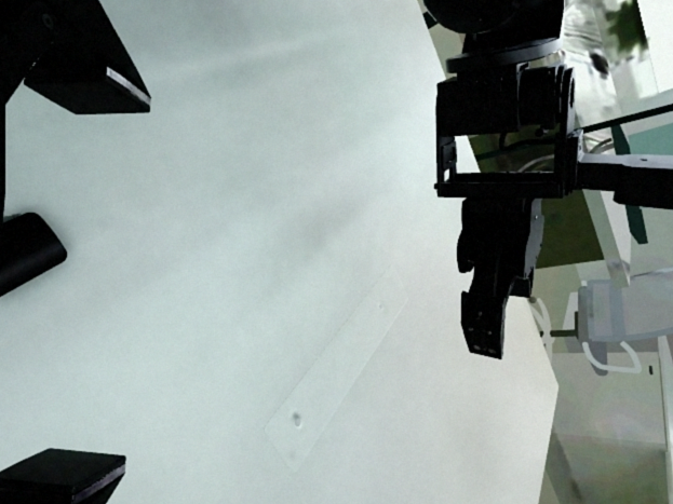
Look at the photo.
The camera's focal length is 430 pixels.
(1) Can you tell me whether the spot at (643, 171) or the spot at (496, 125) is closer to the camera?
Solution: Looks like the spot at (643, 171).
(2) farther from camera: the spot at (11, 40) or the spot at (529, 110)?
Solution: The spot at (529, 110), I'd say.
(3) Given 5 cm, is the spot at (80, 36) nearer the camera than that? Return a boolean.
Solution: false
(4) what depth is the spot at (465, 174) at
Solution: Close to 38.7 cm.
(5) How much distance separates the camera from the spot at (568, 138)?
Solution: 30.3 cm from the camera.
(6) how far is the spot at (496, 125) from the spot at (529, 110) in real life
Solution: Close to 2.5 cm.
